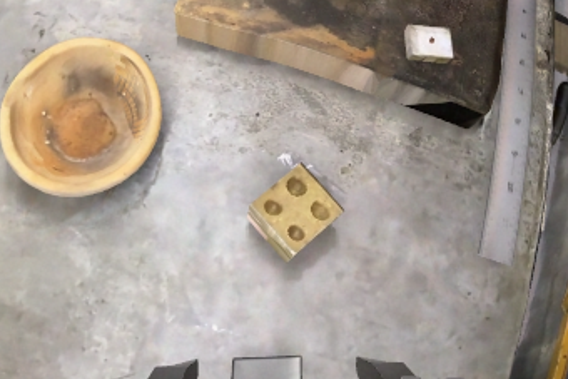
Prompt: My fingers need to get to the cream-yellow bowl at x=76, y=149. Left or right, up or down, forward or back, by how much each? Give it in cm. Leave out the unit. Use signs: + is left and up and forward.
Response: (12, 10, 9)

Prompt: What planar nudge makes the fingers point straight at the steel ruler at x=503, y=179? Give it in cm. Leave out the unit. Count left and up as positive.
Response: (-16, 9)

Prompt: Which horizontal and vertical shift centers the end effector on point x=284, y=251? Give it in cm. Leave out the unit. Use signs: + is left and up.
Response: (-1, 4)

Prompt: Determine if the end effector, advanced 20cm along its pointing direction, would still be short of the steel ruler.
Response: no

